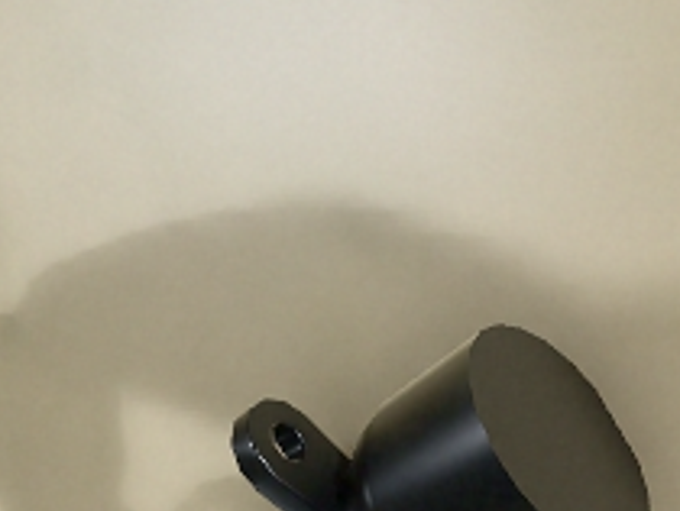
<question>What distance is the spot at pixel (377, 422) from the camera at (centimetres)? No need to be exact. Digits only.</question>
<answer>13</answer>
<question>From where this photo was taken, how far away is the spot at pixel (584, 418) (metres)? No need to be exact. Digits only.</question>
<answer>0.14</answer>
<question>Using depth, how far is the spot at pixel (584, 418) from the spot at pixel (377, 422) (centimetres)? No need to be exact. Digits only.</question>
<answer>2</answer>
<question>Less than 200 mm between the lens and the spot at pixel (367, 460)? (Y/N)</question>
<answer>Y</answer>
